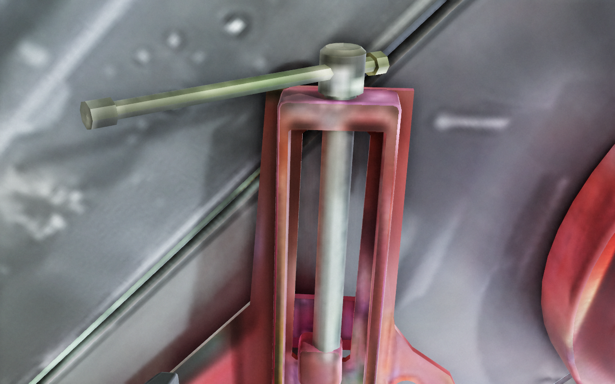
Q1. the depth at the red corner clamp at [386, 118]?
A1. 14.0 cm

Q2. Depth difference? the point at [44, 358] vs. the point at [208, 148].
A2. 2.9 cm

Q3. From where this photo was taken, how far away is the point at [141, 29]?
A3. 14.0 cm

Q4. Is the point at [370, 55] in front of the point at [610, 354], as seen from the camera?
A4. yes

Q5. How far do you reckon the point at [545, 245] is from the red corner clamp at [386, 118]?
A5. 7.2 cm

